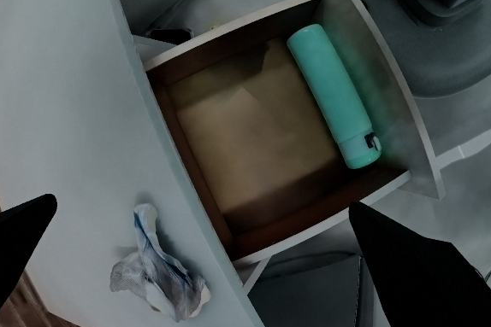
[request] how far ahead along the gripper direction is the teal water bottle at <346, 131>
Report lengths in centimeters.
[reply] 26.2cm.
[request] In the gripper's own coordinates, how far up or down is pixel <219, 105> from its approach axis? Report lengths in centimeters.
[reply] Down 4.7cm.
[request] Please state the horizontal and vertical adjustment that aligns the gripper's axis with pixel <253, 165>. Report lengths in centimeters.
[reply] Right 4.9cm and down 13.6cm.
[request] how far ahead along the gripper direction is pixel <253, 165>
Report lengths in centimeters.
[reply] 30.4cm.
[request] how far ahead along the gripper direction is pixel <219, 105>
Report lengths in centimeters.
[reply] 34.3cm.
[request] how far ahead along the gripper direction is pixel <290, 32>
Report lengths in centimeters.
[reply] 38.5cm.
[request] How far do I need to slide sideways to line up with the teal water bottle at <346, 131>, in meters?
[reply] Right 0.182m.
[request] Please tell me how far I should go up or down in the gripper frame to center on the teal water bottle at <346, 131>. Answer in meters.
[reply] Down 0.066m.
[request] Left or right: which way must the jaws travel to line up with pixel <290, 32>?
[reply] Right.
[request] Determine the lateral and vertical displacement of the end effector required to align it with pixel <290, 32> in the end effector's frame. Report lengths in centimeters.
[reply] Right 11.7cm and up 7.6cm.
